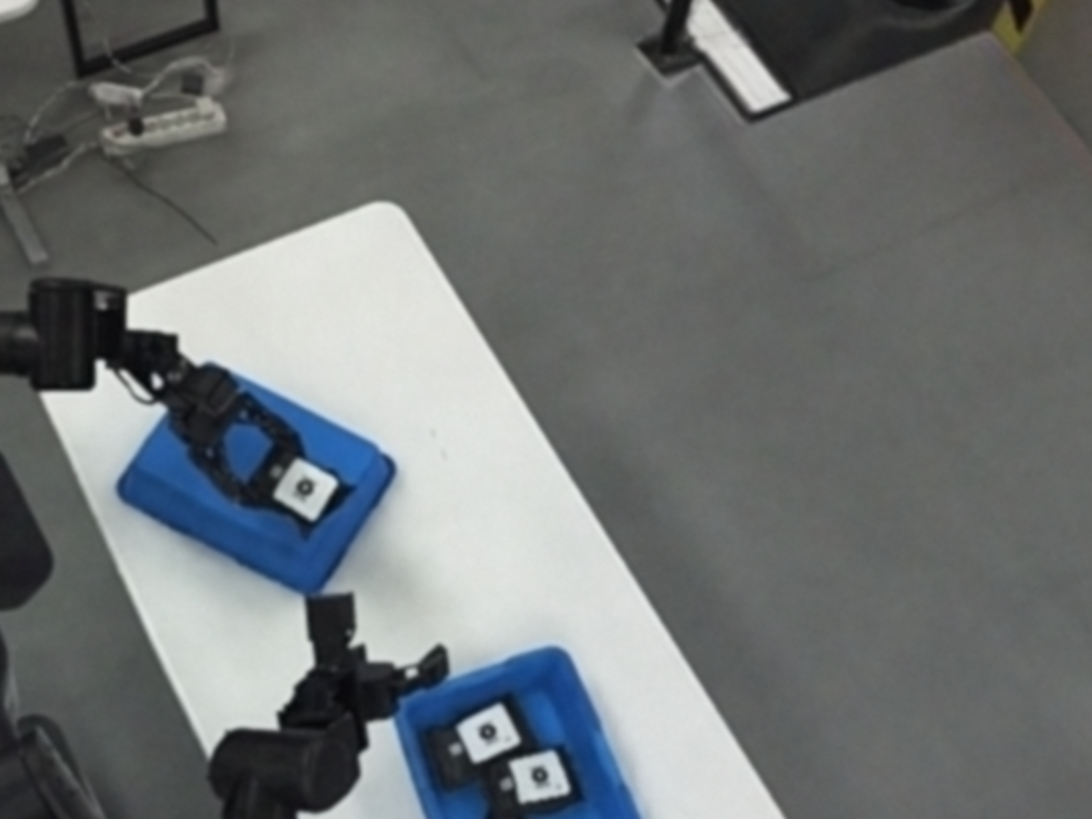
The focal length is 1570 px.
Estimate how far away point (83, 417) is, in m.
2.15
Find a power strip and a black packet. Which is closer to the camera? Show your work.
Power strip: pixel (128, 142), depth ≈ 326.6 cm
Black packet: pixel (306, 487), depth ≈ 187.9 cm
Compare the depths: 187.9 < 326.6
Answer: black packet
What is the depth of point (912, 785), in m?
2.83
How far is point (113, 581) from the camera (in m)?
2.86
